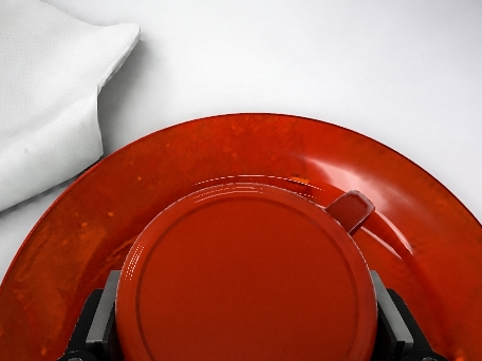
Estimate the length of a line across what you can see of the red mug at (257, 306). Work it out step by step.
Real size ≈ 7.7 cm
Edges: (115, 306), (377, 306)
Size in the image = 377 - 115 = 262 px
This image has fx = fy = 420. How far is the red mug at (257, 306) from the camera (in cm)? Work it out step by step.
Distance from the camera = focal length * real size / size in the image = 420 * 7.7 / 262 = 12.3 cm
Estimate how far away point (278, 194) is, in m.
0.138
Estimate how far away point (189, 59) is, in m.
0.290
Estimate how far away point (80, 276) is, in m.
0.216
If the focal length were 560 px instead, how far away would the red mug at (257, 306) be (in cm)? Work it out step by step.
Distance from the camera = focal length * real size / size in the image = 560 * 7.7 / 262 = 16.5 cm
